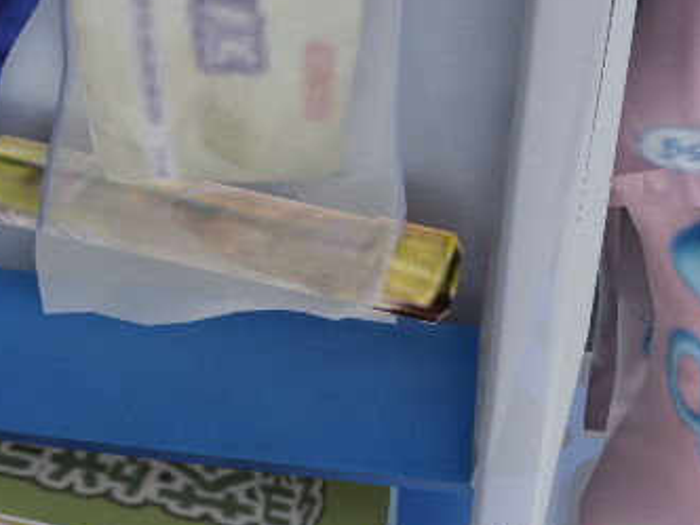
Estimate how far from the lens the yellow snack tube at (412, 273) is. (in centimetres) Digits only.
30.3
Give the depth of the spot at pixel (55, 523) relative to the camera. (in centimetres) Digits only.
28.8
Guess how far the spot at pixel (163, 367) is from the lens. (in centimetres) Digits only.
32.3
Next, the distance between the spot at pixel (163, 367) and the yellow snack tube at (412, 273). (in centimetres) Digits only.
7.6
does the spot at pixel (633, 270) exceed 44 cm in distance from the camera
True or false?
false
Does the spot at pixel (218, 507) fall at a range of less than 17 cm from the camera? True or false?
false
